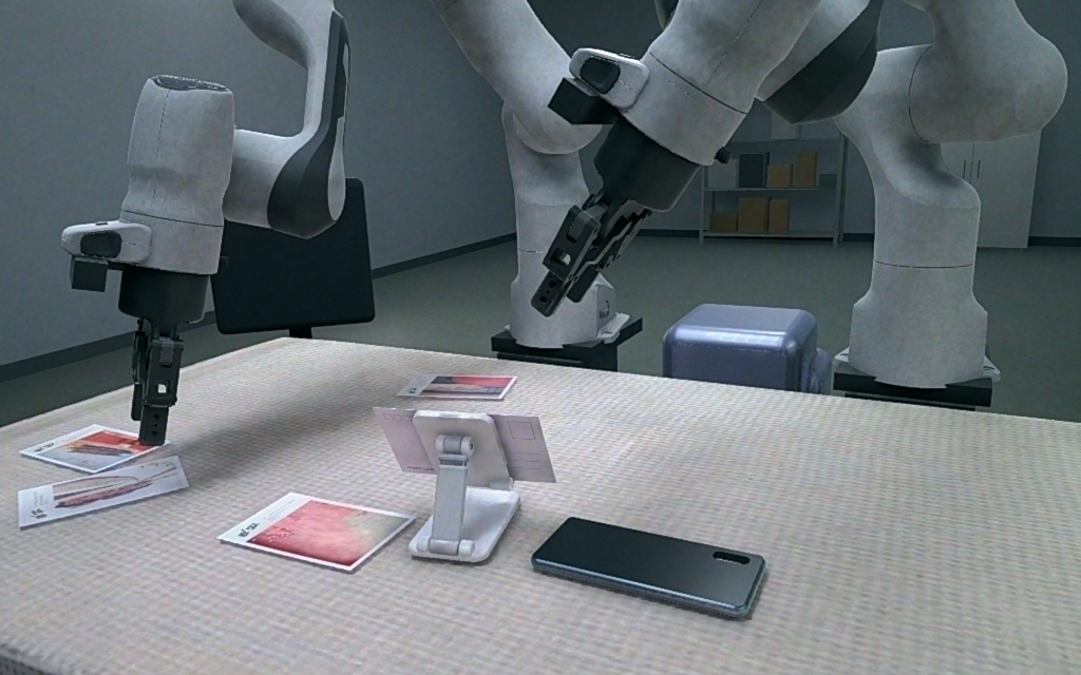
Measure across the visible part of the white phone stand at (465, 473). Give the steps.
Actual size ≈ 11.3 cm
Endpoints: (463, 561), (468, 412)
Apparent size = √((468 - 463)² + (561 - 412)²) = 149 px
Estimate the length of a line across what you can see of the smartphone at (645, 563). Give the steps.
Actual size ≈ 16.2 cm
Endpoints: (544, 541), (757, 588)
Apparent size = √((757 - 544)² + (588 - 541)²) = 218 px
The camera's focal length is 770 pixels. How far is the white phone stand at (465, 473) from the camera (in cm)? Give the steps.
Depth = focal length × actual size / apparent size = 770 × 11.3 / 149 = 58.4 cm
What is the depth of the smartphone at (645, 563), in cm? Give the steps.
Depth = focal length × actual size / apparent size = 770 × 16.2 / 218 = 57.2 cm
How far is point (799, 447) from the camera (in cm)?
78.6
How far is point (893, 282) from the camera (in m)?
0.910
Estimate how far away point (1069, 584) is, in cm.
53.8
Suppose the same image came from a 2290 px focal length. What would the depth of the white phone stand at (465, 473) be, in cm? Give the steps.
Depth = focal length × actual size / apparent size = 2290 × 11.3 / 149 = 173.7 cm
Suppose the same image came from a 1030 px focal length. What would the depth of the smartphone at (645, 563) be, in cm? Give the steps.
Depth = focal length × actual size / apparent size = 1030 × 16.2 / 218 = 76.5 cm
